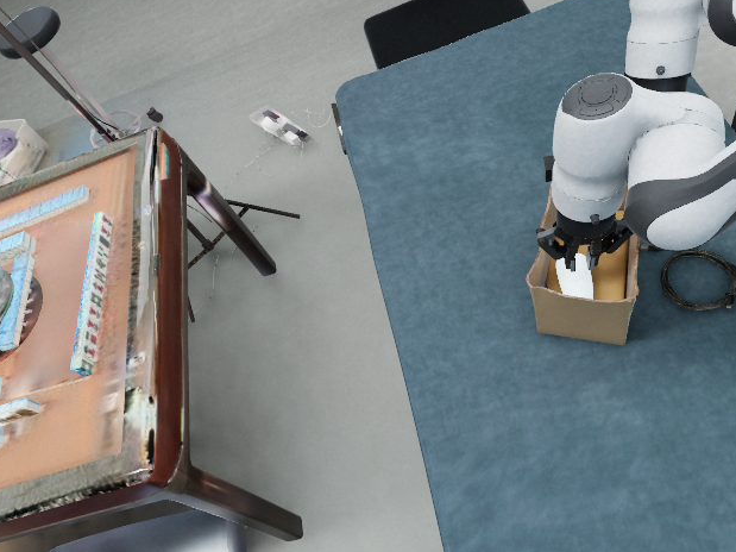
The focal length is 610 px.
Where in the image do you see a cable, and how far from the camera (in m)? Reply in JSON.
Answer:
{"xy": [684, 303], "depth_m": 0.986}

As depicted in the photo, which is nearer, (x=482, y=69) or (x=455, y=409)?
(x=455, y=409)

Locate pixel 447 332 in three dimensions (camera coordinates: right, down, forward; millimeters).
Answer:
(143, 101, 1089)

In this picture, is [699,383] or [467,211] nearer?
[699,383]

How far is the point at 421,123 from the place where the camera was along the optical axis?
137.3cm

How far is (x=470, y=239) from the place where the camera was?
3.855 ft

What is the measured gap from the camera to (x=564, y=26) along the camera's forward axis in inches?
54.95

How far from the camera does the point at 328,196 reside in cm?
237.0

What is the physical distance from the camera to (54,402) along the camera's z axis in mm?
1285

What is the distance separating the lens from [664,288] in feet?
3.299

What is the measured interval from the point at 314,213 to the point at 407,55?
69.9 cm

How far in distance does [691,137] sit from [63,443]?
4.003 ft

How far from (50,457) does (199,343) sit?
984 millimetres

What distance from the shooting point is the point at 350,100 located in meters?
1.484

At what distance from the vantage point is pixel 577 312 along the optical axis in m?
0.927

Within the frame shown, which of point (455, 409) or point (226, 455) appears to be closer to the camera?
point (455, 409)

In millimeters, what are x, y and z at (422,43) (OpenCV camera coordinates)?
(178, -755, 1961)

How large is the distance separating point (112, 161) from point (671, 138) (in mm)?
1457
